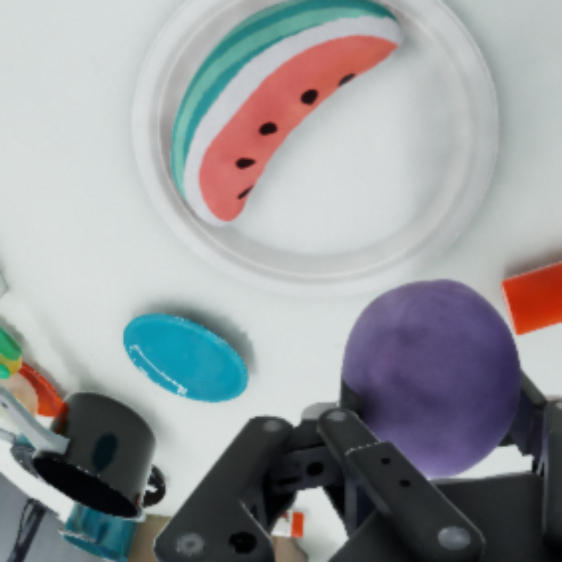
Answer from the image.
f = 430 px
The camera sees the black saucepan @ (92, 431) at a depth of 33.7 cm.
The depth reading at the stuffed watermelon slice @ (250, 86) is 15.1 cm.
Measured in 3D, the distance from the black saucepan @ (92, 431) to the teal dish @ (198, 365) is 12.5 cm.
